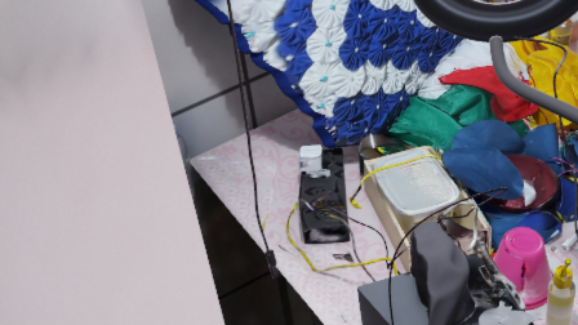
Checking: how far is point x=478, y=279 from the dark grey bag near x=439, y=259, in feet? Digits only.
0.3
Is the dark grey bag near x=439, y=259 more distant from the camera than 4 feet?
No.
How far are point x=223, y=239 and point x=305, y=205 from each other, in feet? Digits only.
1.2
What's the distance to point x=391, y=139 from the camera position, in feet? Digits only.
4.6
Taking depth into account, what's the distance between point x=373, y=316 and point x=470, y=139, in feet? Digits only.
1.4
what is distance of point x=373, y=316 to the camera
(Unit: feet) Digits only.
3.5
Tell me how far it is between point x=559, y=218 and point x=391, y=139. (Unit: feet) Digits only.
0.9
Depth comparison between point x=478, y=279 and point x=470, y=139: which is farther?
point x=470, y=139
